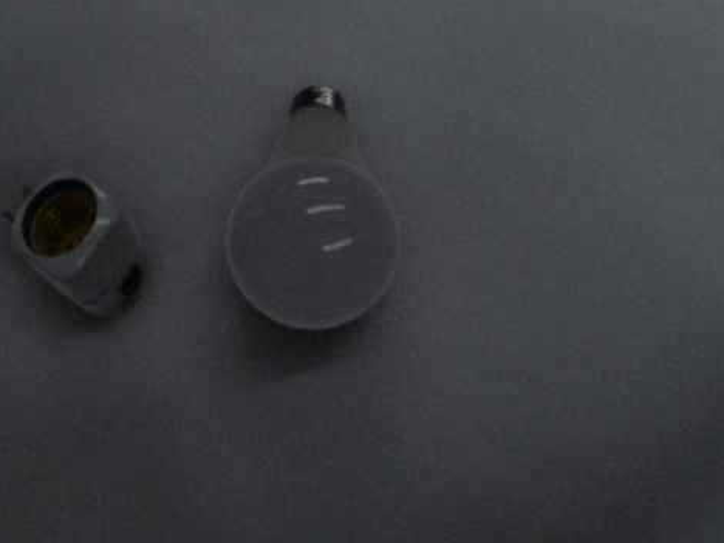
The z-distance from the camera to the white light bulb at pixel (339, 226) is 5 inches.
In this image, the depth of the spot at (392, 401) is roughly 7 inches.
The white bulb socket at pixel (53, 232) and the white light bulb at pixel (339, 226) sit about 5 inches from each other.
Between the spot at (446, 5) and the white bulb socket at pixel (53, 232), the one that comes first in depth is the white bulb socket at pixel (53, 232).
The range from the camera to the spot at (413, 379) is 7 inches.
